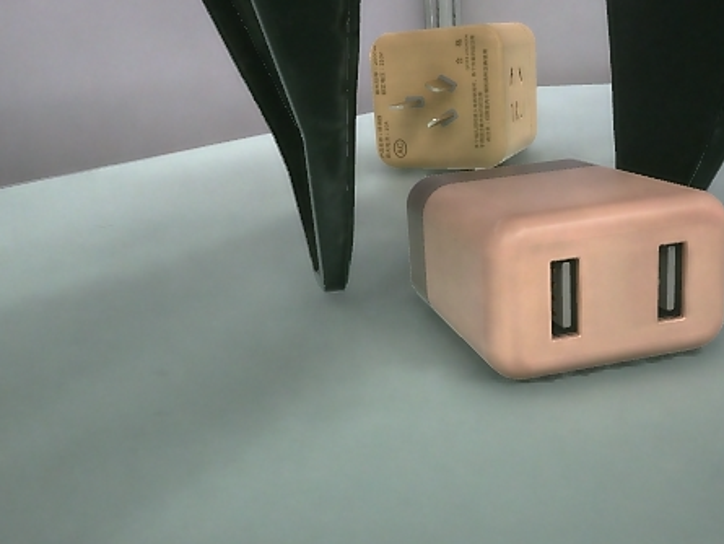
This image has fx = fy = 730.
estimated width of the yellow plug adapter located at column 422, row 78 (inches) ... 2.9
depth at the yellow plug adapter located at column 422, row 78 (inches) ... 11.7
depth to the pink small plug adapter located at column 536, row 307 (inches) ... 4.3
